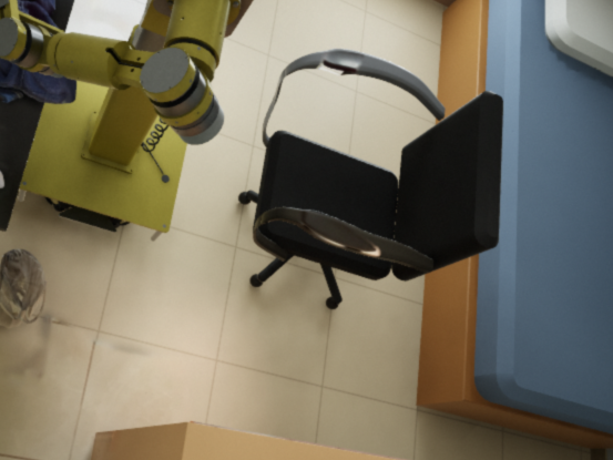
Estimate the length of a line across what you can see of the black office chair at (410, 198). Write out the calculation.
Real span ≈ 76.6 cm
Edges: (264, 157), (499, 224)
Span in the image = √((499 − 264)² + (224 − 157)²) = 244 px
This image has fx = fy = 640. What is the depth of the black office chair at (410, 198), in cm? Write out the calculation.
Depth = focal length × real span / span in the image = 640 × 76.6 / 244 = 200.9 cm
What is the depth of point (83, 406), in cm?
216.8
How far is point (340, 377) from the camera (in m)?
2.555
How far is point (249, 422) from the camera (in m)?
2.369
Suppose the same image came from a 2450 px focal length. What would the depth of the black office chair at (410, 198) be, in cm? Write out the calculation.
Depth = focal length × real span / span in the image = 2450 × 76.6 / 244 = 769.1 cm
